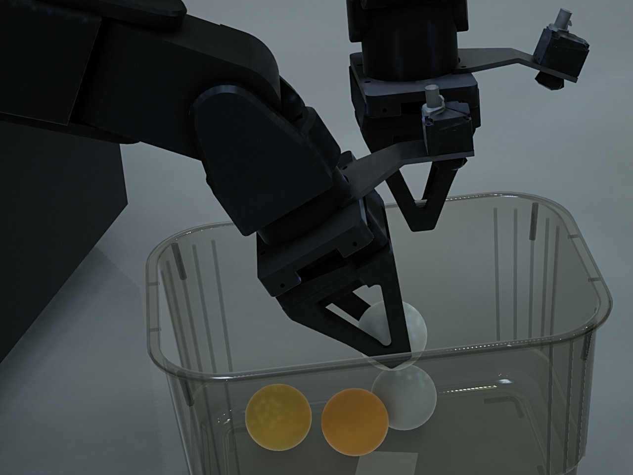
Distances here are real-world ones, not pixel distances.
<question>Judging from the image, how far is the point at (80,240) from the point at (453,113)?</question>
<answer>379 mm</answer>
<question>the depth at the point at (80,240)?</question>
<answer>1231 mm</answer>
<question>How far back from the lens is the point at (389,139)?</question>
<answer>1032 mm</answer>
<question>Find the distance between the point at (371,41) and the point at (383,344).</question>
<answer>178 mm</answer>
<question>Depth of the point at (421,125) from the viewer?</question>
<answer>1030 mm</answer>
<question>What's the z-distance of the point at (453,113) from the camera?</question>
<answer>944 mm</answer>
